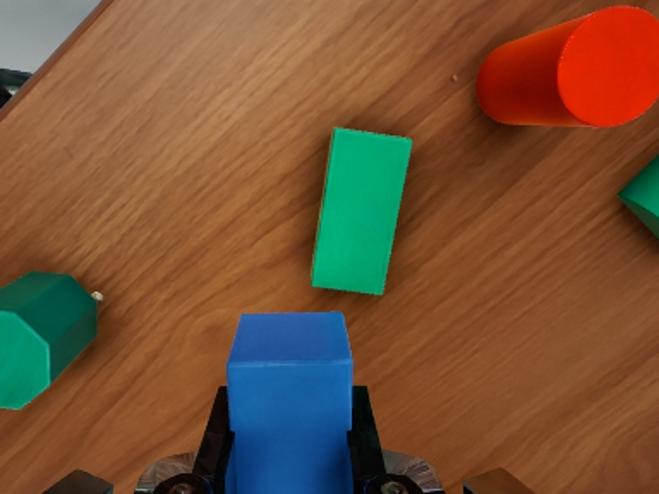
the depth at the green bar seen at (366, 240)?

0.185 m

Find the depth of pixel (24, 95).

0.178 m

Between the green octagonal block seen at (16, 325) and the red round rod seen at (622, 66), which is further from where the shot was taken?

The green octagonal block

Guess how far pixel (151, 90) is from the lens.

0.181 m

